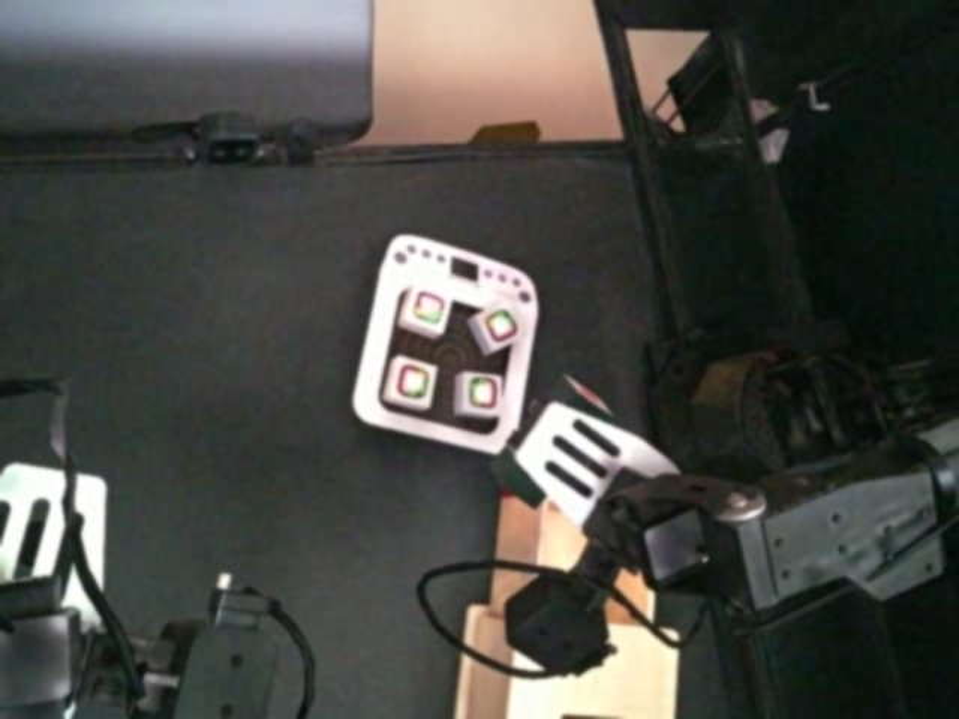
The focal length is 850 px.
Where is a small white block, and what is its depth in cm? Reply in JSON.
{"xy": [424, 307], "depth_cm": 73.6}
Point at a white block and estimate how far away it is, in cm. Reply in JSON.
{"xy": [468, 391], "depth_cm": 73.7}
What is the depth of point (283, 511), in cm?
71.4
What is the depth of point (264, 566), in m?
0.700
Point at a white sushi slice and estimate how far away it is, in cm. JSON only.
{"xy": [505, 328], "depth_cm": 76.2}
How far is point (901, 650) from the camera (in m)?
0.912
